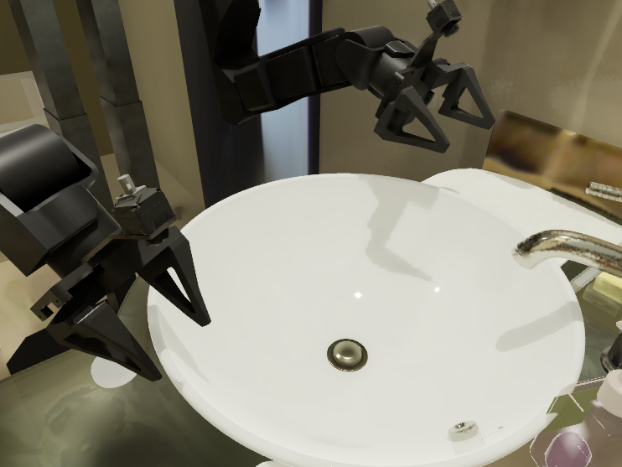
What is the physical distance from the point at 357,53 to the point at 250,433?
0.443 m

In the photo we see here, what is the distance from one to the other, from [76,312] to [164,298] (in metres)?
0.152

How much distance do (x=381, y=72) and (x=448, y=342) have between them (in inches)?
13.46

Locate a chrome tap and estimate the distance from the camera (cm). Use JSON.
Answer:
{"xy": [528, 249], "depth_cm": 41.1}

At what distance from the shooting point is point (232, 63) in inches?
30.88

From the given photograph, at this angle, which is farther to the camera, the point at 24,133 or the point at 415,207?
the point at 415,207

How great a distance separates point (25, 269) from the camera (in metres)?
0.323

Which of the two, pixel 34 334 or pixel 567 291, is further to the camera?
pixel 34 334

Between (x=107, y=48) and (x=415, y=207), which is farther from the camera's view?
(x=107, y=48)

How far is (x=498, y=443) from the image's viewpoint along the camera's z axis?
32.7 centimetres

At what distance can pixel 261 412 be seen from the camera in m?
0.430

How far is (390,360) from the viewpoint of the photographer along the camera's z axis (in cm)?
55.7

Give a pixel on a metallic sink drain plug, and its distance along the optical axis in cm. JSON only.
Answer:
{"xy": [341, 351], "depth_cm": 56.1}

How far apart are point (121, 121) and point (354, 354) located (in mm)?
555

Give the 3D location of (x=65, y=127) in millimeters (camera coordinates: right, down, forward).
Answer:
(-392, -170, 707)

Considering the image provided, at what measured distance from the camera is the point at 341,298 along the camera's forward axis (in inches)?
24.77

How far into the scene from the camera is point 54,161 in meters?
0.321

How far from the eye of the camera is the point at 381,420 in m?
0.461

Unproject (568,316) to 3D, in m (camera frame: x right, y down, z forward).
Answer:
(0.254, 0.082, 0.436)
